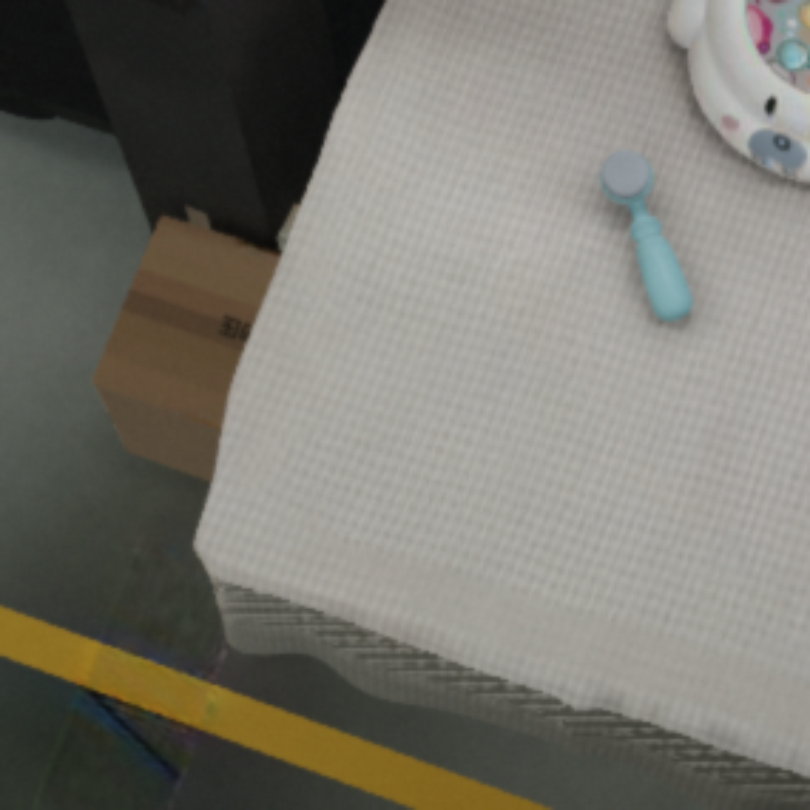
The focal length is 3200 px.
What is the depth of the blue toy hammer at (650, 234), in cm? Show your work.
Physical span: about 12.6 cm
Edges: (616, 150), (684, 315)
Apparent span = sqrt((684 - 616)^2 + (315 - 150)^2) = 178 px
Distance from the camera = focal length * physical span / apparent span = 3200 * 12.6 / 178 = 226.5 cm
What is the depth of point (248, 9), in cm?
246.3
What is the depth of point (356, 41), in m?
2.959
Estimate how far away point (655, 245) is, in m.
2.256
